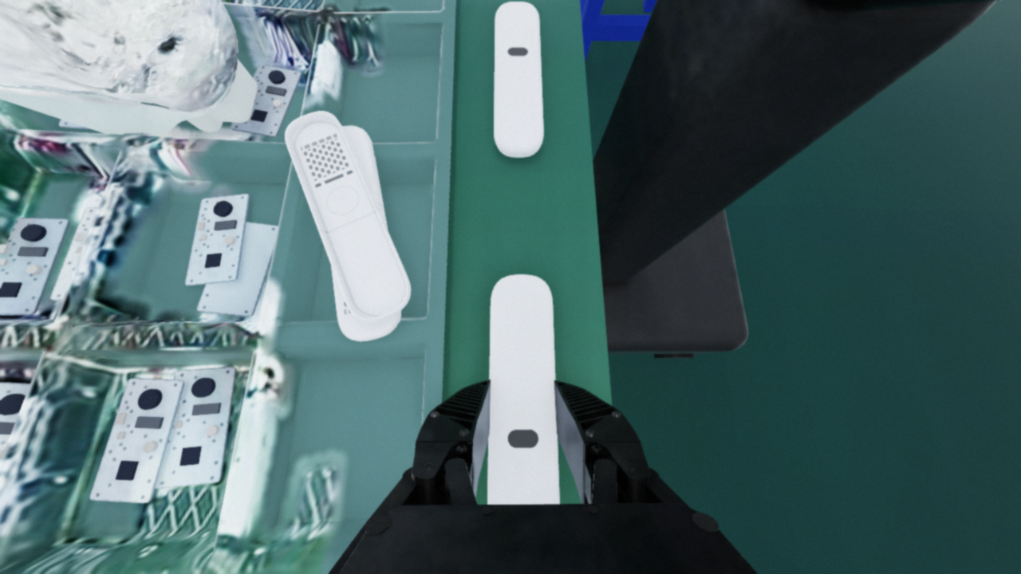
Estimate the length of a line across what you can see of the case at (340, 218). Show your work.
True span ≈ 3.7 cm
Endpoints: (317, 227), (376, 205)
Span in the image = √((376 − 317)² + (227 − 205)²) = 63 px
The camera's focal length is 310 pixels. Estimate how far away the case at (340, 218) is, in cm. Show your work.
Distance = focal length × true span / span in the image = 310 × 3.7 / 63 = 18.2 cm
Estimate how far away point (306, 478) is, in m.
0.19
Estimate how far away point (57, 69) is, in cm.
19.4
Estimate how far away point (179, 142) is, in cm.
21.0
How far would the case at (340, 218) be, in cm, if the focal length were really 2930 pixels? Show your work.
Distance = focal length × true span / span in the image = 2930 × 3.7 / 63 = 172.1 cm
